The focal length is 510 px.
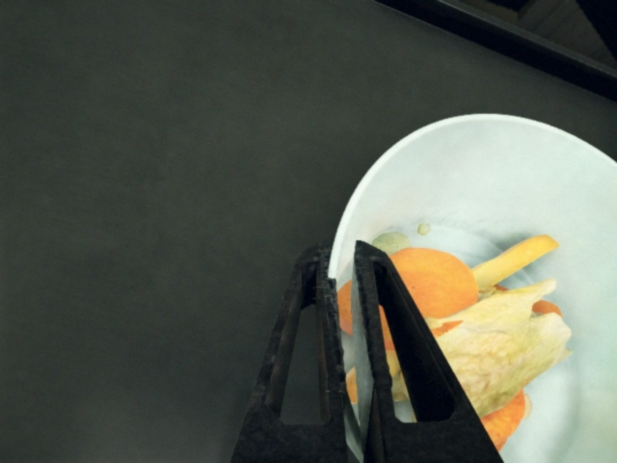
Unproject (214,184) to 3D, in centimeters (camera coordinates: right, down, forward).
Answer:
(-3.2, -1.6, 17.5)

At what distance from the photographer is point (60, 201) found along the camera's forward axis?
0.520 ft

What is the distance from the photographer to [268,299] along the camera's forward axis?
16.7 centimetres

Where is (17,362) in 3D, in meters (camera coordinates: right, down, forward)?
(-0.080, 0.036, 0.140)

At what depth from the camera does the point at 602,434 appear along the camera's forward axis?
6.03 inches

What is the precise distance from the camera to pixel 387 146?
0.665ft

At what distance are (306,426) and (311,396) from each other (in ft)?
0.301

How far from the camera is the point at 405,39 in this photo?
226 mm

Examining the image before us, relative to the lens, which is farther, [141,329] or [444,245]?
[444,245]

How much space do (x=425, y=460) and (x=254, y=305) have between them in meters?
0.103

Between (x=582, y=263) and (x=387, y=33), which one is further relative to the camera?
(x=387, y=33)

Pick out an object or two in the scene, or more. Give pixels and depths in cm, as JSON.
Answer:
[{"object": "yellow-orange food strip", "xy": [520, 251], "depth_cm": 16.7}]

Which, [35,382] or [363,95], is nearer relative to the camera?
[35,382]

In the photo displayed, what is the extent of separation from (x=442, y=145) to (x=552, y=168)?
3.9cm

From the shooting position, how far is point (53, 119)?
0.167 metres

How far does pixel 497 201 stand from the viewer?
0.546 ft

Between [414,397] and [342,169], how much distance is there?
0.360 ft

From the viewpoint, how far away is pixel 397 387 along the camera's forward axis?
0.472ft
